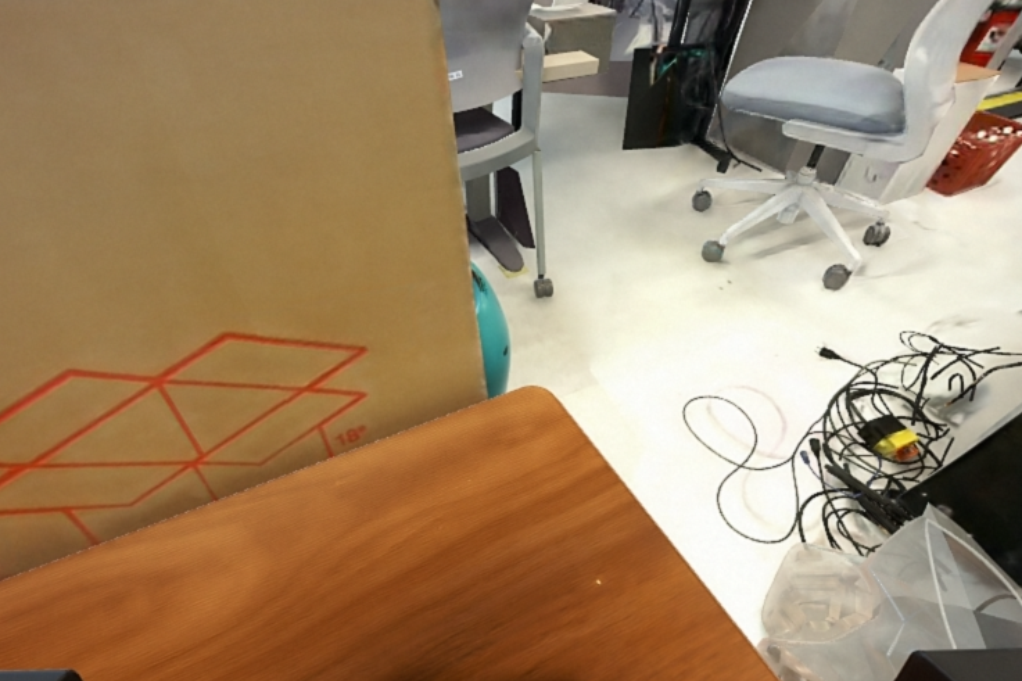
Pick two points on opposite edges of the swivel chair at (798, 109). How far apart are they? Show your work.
Real size ~ 52.1 cm
Edges: (728, 81), (919, 157)
Size in pixels = sqrt((919 - 728)**2 + (157 - 81)**2) = 206 px
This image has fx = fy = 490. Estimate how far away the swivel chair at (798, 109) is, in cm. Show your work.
Depth = focal length * real size / size in pixels = 490 * 52.1 / 206 = 123.9 cm
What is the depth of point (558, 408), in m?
0.231
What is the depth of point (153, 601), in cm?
17.3
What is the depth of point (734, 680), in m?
0.156
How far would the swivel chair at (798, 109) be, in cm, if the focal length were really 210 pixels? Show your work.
Depth = focal length * real size / size in pixels = 210 * 52.1 / 206 = 53.1 cm
